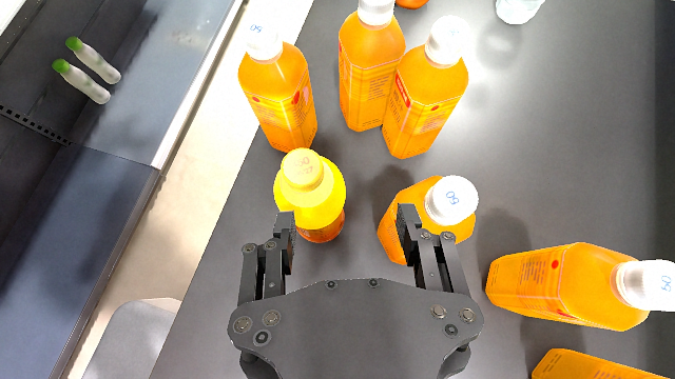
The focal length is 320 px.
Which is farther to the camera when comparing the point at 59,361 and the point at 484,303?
the point at 59,361

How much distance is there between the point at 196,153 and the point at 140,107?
0.809 feet

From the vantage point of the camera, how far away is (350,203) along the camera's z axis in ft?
1.44

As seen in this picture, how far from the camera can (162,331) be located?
0.86m

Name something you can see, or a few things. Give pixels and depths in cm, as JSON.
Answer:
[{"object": "white capped juice bottle", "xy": [367, 44], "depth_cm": 30.9}, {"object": "small white bottle", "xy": [87, 58], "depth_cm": 109.0}]

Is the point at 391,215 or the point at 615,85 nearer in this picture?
the point at 391,215

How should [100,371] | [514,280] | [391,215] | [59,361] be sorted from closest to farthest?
[391,215]
[514,280]
[100,371]
[59,361]

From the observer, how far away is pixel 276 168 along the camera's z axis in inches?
17.95

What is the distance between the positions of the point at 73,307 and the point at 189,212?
0.45 meters

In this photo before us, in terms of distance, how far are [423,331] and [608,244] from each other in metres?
0.45

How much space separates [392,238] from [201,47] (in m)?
1.25

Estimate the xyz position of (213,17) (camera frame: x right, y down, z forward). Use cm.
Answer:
(-49.8, -69.3, 129.4)

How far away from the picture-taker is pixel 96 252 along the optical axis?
3.490ft

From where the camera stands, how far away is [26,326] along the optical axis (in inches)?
39.57

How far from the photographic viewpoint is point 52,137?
1.10m

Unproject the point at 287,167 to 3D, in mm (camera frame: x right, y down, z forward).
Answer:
(-36, -16, 234)

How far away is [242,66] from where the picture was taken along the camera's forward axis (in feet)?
1.00

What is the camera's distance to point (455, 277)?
0.13m
